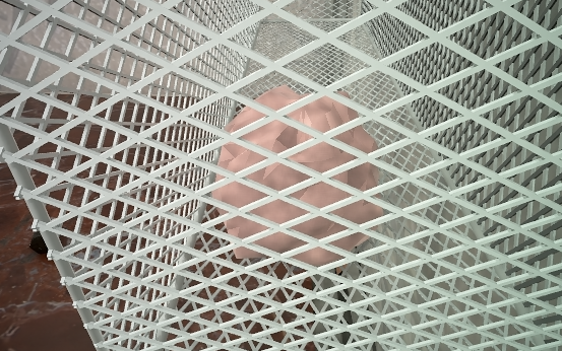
Looking at this photo, what's the depth of the point at (18, 248)? In mm, please. -> About 378 mm
farther from camera: the point at (45, 253) or the point at (516, 36)? -> The point at (45, 253)
Please tell me the depth of the point at (135, 41) as seen from the camera. In mm, please. -> About 652 mm
What's the range from the camera to the point at (365, 187)? In mm, please. -> About 90 mm
Estimate depth: the point at (50, 207). In mm, please. -> About 427 mm
Give me the depth of the point at (277, 285). In mm, please. -> About 55 mm
In three-dimensional space, how far apart are the point at (365, 187) and the point at (516, 36)? In mm, please. -> About 59 mm
